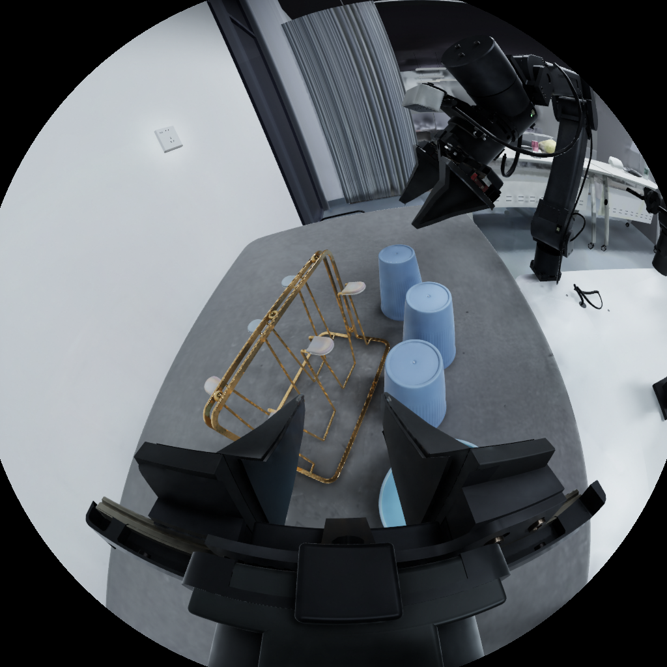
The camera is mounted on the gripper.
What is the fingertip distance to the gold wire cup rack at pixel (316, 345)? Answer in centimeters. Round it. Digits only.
11
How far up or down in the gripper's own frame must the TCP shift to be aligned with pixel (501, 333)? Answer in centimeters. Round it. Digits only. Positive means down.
3
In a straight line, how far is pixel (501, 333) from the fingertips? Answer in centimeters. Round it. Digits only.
33
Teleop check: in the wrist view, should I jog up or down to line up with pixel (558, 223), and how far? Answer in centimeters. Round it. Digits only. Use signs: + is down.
-16
